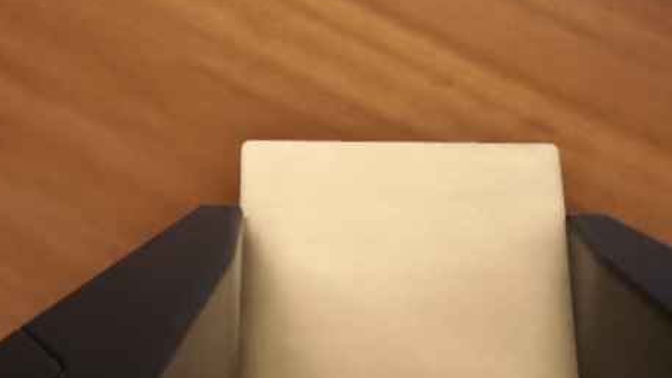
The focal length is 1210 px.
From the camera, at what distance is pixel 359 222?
10.7 centimetres

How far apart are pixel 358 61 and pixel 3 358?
0.270 feet

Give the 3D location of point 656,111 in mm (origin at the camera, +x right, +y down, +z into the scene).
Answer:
(38, -9, 145)

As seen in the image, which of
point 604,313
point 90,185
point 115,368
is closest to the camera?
point 115,368

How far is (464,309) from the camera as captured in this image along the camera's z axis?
104 millimetres

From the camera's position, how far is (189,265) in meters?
0.090

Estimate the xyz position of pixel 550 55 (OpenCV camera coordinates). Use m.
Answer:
(0.026, -0.016, 0.148)

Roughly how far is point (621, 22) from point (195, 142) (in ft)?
0.178

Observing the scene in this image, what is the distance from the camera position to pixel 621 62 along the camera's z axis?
0.148 meters

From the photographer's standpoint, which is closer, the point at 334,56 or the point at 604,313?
the point at 604,313

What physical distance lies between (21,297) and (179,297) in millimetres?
55

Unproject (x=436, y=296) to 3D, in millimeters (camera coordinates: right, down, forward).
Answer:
(9, 9, 104)

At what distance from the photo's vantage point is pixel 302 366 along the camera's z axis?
0.101 metres

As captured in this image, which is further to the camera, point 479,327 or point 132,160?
point 132,160

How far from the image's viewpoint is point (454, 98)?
0.145 meters

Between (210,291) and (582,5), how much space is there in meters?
0.082

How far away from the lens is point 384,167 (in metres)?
0.109

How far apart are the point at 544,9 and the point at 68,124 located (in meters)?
0.060

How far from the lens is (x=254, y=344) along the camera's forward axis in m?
0.102

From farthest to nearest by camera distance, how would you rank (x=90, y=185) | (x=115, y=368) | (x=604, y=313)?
(x=90, y=185), (x=604, y=313), (x=115, y=368)

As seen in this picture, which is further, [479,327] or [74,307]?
[479,327]

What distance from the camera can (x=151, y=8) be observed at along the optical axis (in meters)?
0.149
